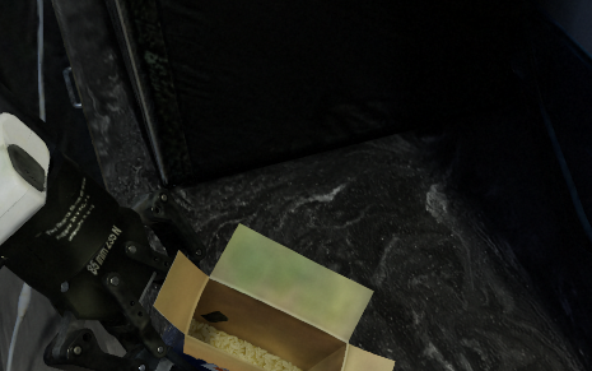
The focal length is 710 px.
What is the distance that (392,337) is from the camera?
0.731 meters

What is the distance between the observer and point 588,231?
2.630 feet

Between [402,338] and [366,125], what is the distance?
0.297m

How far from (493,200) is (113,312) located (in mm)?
535

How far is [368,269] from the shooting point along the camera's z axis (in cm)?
79.4

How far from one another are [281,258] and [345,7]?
0.380 meters

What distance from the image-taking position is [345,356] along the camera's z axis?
0.495 meters

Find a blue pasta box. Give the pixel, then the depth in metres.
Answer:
[321, 307], 0.498 metres

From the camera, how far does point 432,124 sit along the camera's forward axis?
95.3cm

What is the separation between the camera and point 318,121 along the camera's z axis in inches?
34.68

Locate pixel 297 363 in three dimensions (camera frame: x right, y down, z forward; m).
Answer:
(0.002, 0.141, 0.560)

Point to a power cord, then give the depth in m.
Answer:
(539, 94), 0.946 m

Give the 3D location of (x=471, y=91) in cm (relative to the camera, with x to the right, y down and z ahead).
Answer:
(23.2, -12.3, 92.7)

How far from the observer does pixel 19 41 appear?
1484 mm

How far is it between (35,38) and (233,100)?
0.822m

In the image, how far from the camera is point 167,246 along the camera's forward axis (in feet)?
1.746
